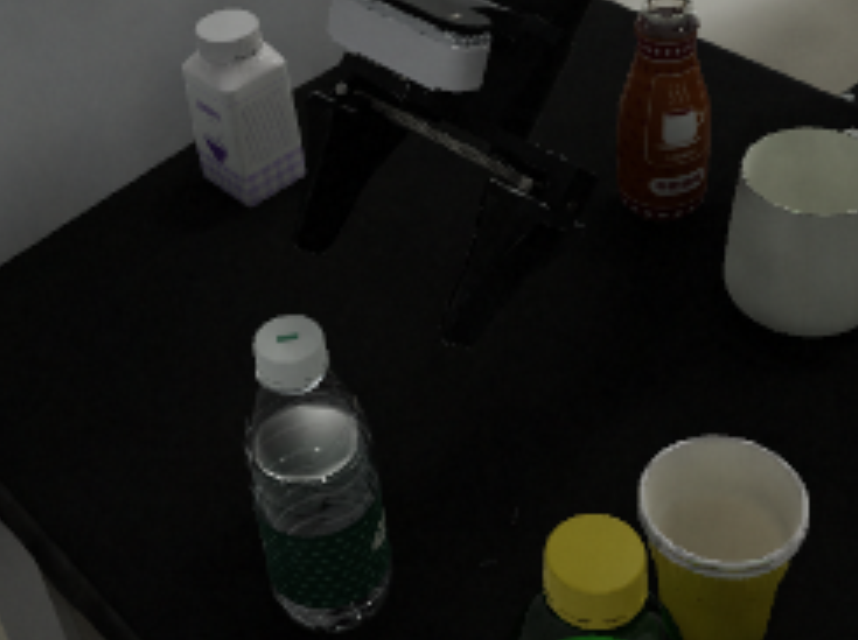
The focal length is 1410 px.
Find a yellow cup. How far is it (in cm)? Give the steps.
Position in the image: (719, 484)
Opposite edges: (638, 503), (808, 503)
Size in the image = 808 - 638 = 170 px
Real size ≈ 7.4 cm
Distance = focal length · real size / size in the image = 1410 · 7.4 / 170 = 61.4 cm
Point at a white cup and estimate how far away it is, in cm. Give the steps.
Position in the image: (807, 267)
Opposite edges: (808, 130), (808, 334)
Size in the image = 334 - 130 = 204 px
Real size ≈ 12.0 cm
Distance = focal length · real size / size in the image = 1410 · 12.0 / 204 = 82.9 cm
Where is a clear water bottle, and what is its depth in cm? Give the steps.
Position in the image: (320, 526)
Opposite edges: (255, 508), (381, 489)
Size in the image = √((381 - 255)² + (508 - 489)²) = 127 px
Real size ≈ 5.8 cm
Distance = focal length · real size / size in the image = 1410 · 5.8 / 127 = 64.4 cm
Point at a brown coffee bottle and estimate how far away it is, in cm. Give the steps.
Position in the image: (677, 166)
Opposite edges: (619, 96), (707, 96)
Size in the image = 707 - 619 = 88 px
Real size ≈ 5.3 cm
Distance = focal length · real size / size in the image = 1410 · 5.3 / 88 = 84.9 cm
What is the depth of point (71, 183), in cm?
96.4
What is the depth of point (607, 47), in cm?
108.5
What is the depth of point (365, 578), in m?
0.669
